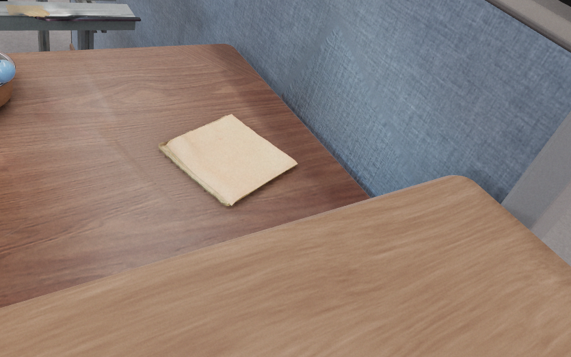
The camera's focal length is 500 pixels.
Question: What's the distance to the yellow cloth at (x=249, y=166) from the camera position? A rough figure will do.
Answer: 0.51 m

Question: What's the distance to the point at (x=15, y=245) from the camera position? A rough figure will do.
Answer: 0.38 m

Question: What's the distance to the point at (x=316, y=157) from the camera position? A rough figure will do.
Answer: 0.55 m

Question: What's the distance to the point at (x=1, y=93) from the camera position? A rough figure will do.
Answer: 0.48 m

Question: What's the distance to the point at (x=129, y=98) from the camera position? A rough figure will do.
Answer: 0.55 m

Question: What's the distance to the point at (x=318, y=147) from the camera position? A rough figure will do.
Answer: 0.57 m

